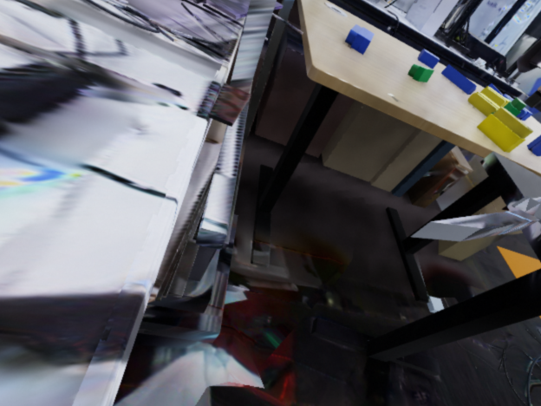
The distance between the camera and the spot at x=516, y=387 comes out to 1.14m.
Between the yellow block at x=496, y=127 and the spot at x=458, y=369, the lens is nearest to the yellow block at x=496, y=127.
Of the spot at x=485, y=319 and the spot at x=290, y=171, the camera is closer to the spot at x=485, y=319.
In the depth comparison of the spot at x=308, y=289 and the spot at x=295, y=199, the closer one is the spot at x=308, y=289.
